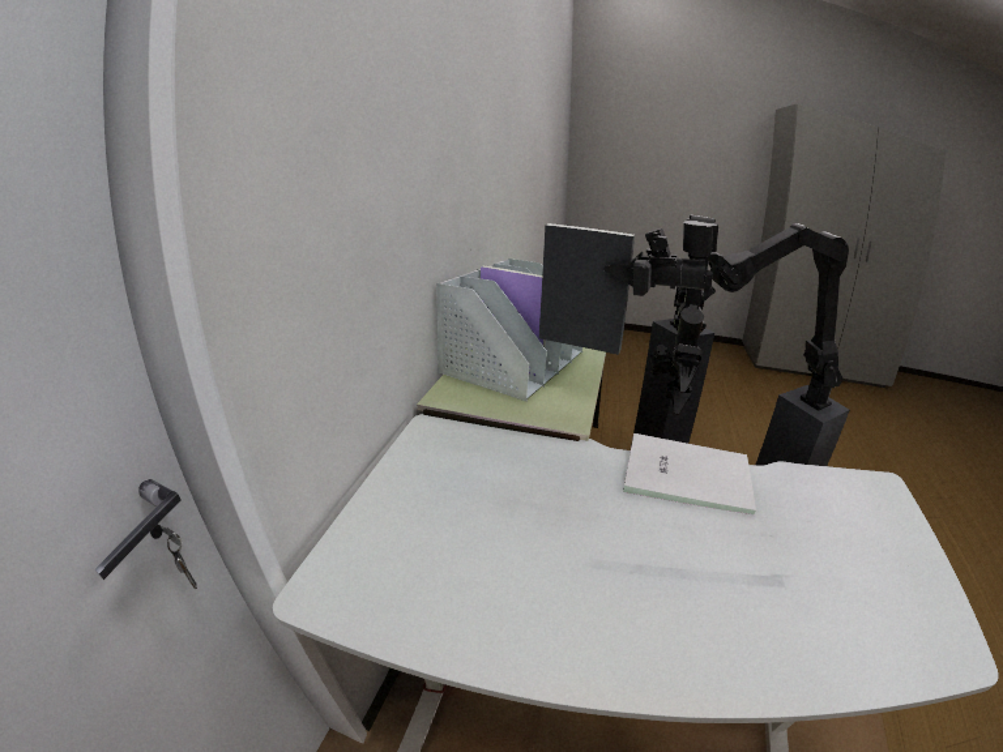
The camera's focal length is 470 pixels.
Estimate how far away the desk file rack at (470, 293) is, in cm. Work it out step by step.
True span ≈ 33.0 cm
Edges: (436, 303), (544, 386)
Span in pixels = √((544 - 436)² + (386 - 303)²) = 136 px
Distance = focal length × true span / span in pixels = 470 × 33.0 / 136 = 114.0 cm
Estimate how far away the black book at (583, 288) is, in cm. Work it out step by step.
True span ≈ 18.5 cm
Edges: (542, 284), (628, 294)
Span in pixels = √((628 - 542)² + (294 - 284)²) = 87 px
Distance = focal length × true span / span in pixels = 470 × 18.5 / 87 = 99.9 cm
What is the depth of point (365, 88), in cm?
65.0
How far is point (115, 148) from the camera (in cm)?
33.6
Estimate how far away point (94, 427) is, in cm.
38.7
